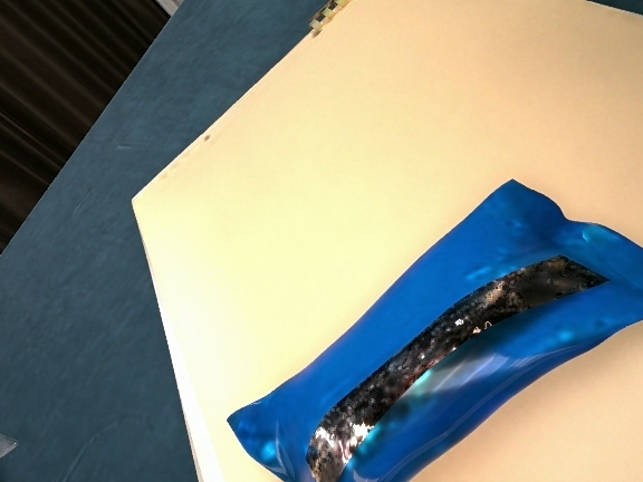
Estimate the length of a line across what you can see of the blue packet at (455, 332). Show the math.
Actual span: about 12.4 cm
Edges: (259, 463), (613, 229)
Span in the image = sqrt((613 - 259)^2 + (463 - 229)^2) = 424 px
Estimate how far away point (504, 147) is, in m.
0.202
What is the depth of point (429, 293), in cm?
16.3
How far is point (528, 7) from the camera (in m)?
0.231
